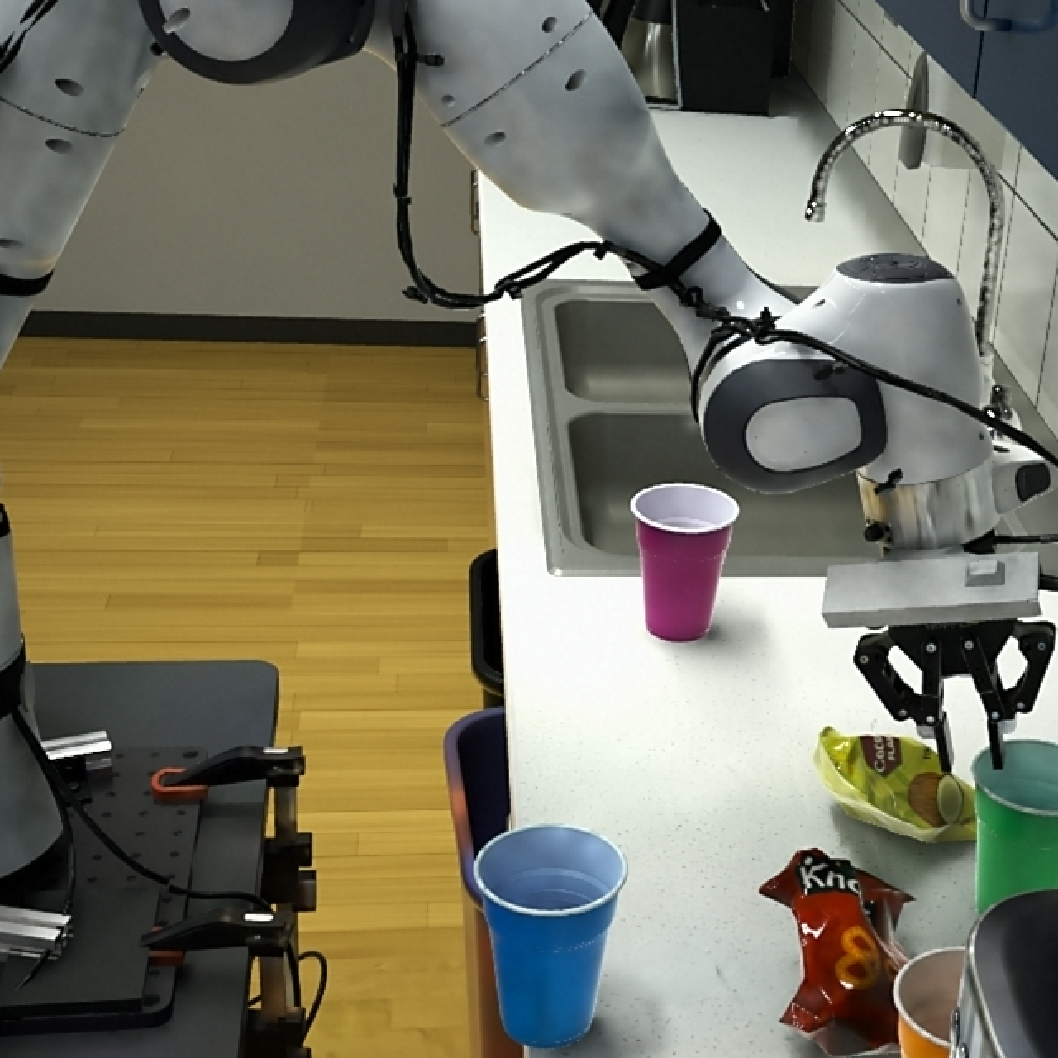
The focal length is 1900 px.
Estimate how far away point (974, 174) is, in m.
2.486
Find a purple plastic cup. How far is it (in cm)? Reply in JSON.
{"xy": [675, 519], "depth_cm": 167.7}
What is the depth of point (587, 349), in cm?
247.9
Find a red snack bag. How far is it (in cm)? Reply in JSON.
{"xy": [852, 910], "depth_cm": 121.7}
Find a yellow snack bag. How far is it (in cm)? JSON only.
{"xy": [901, 776], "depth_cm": 140.4}
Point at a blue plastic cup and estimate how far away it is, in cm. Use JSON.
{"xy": [572, 898], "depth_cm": 120.8}
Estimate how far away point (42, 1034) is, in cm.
116.7
